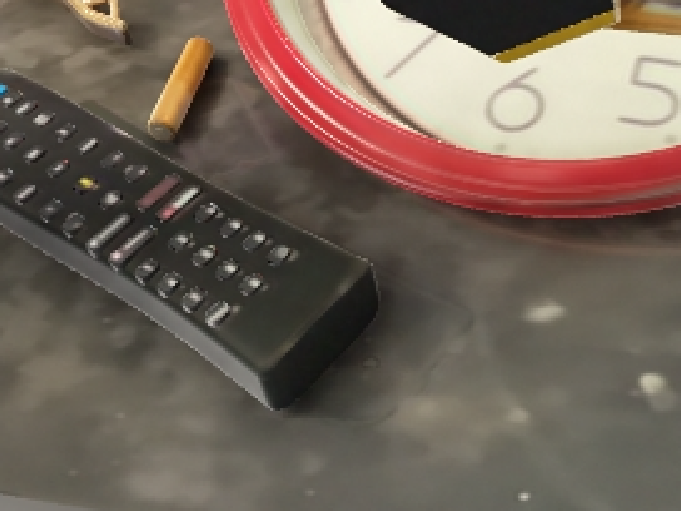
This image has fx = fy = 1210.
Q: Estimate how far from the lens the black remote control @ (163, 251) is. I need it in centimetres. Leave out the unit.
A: 37.1
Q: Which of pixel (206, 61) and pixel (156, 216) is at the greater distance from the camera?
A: pixel (206, 61)
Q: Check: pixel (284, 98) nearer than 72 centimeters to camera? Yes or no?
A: Yes.
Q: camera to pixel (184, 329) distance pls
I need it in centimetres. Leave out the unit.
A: 36.5
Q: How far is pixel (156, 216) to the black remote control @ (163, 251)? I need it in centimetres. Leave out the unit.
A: 1.4
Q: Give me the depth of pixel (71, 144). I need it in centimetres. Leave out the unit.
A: 41.0
